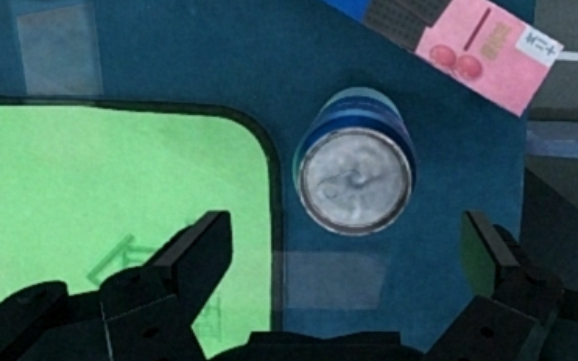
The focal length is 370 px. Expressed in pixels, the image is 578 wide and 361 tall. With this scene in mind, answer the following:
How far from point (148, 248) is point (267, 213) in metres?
0.100

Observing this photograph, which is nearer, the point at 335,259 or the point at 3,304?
the point at 3,304

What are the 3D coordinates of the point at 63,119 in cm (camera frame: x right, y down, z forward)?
(-15.9, -5.3, 31.6)

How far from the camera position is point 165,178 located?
31.8 centimetres

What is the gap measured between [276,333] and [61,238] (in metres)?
0.317

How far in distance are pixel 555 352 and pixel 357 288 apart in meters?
0.246

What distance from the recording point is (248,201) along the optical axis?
0.312m

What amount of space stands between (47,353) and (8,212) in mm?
294

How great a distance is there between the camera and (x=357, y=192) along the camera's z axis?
0.176 metres

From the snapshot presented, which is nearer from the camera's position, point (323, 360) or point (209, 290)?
point (323, 360)

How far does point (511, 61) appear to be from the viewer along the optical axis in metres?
0.192

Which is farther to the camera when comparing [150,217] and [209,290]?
[150,217]

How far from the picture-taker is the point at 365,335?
0.269 ft

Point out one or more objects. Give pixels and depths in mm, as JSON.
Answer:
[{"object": "blue drink can", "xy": [354, 185], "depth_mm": 175}]

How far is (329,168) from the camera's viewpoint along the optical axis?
17.5 cm

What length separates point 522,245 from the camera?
20.73 inches

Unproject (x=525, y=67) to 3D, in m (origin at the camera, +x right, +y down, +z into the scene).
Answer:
(0.148, -0.069, 0.191)

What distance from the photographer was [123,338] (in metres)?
0.082
